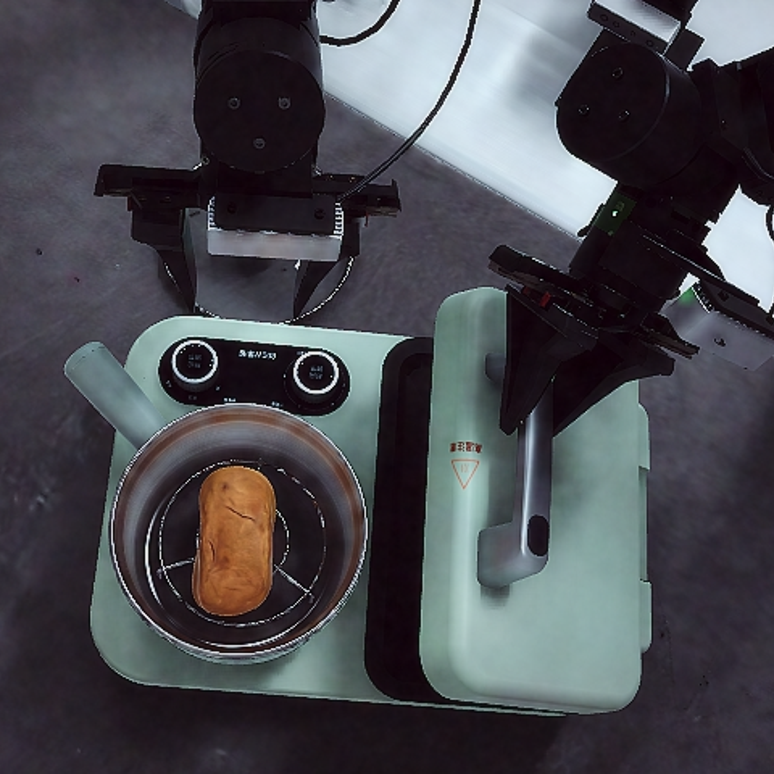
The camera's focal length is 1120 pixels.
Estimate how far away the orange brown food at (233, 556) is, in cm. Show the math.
True size ≈ 9.3 cm
Opposite edges: (230, 615), (238, 466)
Apparent size = √((238 − 230)² + (615 − 466)²) = 149 px
Depth = focal length × true size ÷ apparent size = 1120 × 9.3 ÷ 149 = 69.9 cm
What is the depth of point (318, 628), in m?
0.667
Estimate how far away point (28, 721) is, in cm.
77.2
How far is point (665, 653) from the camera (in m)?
0.825
